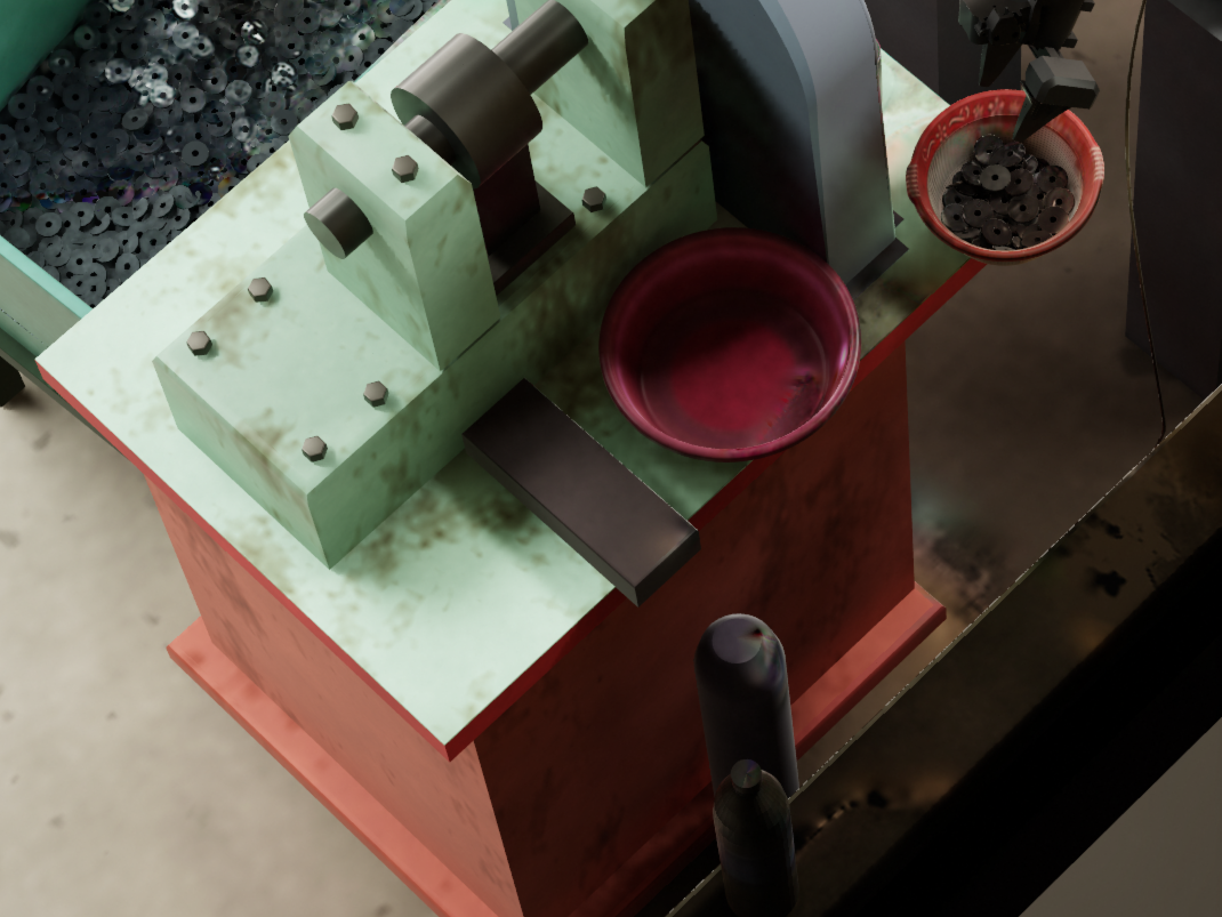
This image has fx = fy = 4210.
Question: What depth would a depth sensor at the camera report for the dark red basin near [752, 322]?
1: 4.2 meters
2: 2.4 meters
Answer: 1

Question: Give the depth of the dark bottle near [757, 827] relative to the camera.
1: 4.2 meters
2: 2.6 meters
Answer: 1

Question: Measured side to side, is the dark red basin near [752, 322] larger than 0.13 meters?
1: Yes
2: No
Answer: 1

